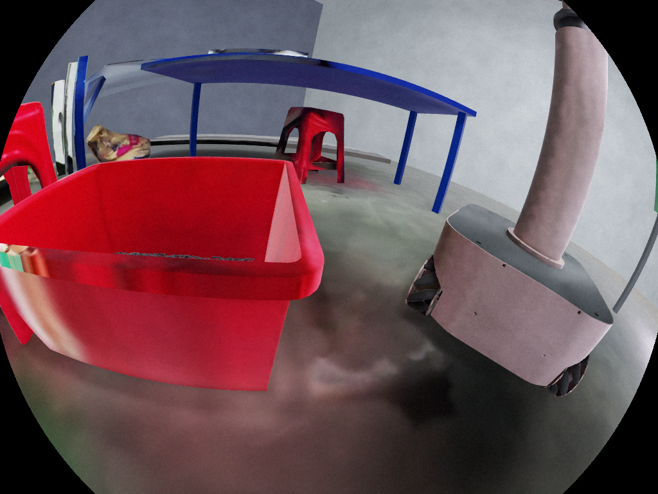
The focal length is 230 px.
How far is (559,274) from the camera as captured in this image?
0.334 m

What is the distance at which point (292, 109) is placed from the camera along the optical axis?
4.575 ft

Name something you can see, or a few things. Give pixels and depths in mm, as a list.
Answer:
- red plastic bin (175,304): 175 mm
- red stool (310,159): 1397 mm

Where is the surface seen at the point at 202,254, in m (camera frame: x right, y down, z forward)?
(-0.347, 0.020, 0.576)

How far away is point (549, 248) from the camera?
0.365 m

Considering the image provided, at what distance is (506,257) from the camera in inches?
13.61

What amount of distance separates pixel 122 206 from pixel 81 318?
1.463 feet

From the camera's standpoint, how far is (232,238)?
22.85 inches

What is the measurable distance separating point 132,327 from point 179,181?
0.425m

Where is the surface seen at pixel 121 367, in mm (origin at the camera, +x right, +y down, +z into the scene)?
(-342, 199, 241)

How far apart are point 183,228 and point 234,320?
0.465 meters

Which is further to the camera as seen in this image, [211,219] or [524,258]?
[211,219]

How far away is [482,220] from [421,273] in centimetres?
25.2

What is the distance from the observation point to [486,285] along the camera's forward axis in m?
0.353

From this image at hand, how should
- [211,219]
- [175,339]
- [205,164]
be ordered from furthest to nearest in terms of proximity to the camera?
[211,219], [205,164], [175,339]

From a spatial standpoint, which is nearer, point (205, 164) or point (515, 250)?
point (515, 250)

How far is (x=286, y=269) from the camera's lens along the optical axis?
16.2 centimetres

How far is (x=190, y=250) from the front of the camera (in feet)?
1.850
